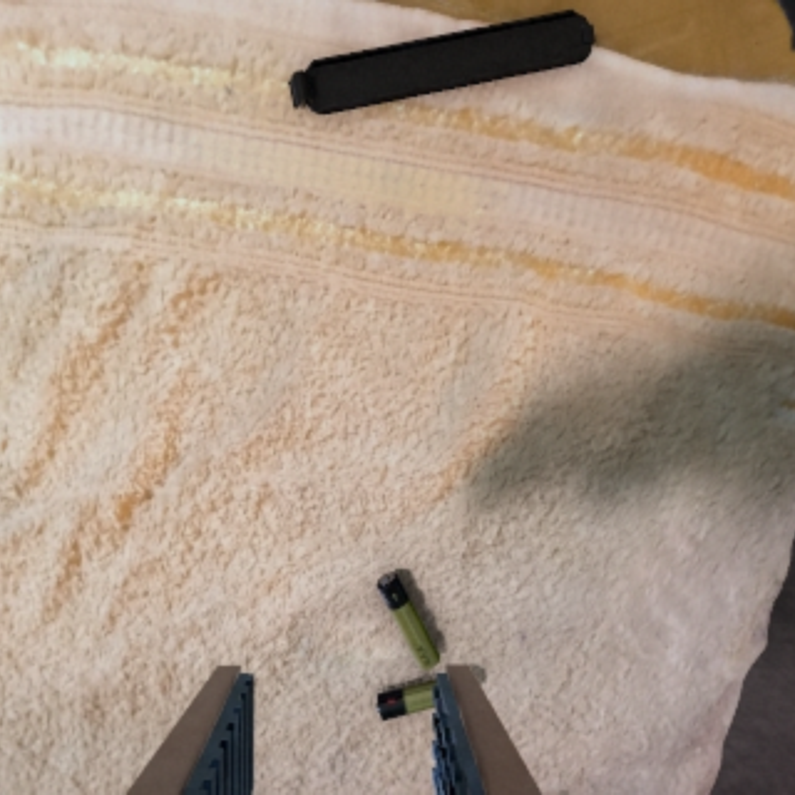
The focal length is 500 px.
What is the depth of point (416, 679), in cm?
22.2
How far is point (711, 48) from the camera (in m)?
0.199
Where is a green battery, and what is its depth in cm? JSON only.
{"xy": [423, 699], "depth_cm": 21.2}
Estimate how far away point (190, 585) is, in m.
0.210
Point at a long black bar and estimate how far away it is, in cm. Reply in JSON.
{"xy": [455, 53], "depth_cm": 18.7}
